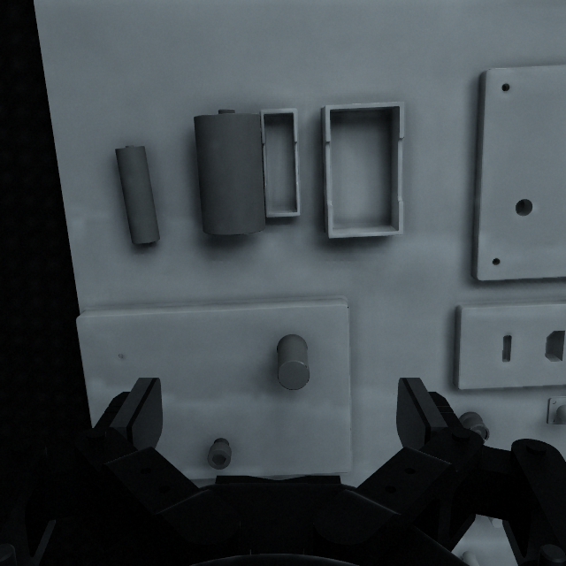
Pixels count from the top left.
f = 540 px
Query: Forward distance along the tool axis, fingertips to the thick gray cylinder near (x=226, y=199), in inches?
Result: Measured along the approach axis, the fingertips are short of the thick gray cylinder near (x=226, y=199) by 3.1 inches.
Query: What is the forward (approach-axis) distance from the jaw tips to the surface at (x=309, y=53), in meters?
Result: In the pointing direction, the distance still to close between the jaws and the surface at (x=309, y=53) is 0.113 meters.
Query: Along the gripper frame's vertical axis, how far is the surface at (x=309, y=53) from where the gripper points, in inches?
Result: The gripper's vertical error to the surface at (x=309, y=53), expressed in its own frame, is 5.3 inches up.
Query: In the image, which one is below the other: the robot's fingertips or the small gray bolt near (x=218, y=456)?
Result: In the image, the small gray bolt near (x=218, y=456) is below the robot's fingertips.
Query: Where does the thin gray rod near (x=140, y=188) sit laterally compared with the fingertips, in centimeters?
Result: Measured left/right from the fingertips, the thin gray rod near (x=140, y=188) sits 7.2 centimeters left.
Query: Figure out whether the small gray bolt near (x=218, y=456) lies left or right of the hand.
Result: Measured against the claw, the small gray bolt near (x=218, y=456) lies left.
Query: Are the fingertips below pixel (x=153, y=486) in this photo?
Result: No.
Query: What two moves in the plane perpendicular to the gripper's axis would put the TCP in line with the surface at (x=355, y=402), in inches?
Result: The alignment correction needed for the surface at (x=355, y=402) in the end effector's frame is 1.8 inches right and 2.4 inches down.
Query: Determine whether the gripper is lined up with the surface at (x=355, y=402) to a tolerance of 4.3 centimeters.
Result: No
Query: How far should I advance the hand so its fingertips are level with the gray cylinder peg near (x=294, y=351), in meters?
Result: Depth-wise, along the approach, the gray cylinder peg near (x=294, y=351) lies in front of the fingers by 0.075 meters.
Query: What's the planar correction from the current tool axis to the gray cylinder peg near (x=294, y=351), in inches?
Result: Aligning the claw with the gray cylinder peg near (x=294, y=351) in the gripper's own frame takes 0.3 inches right and 0.5 inches down.
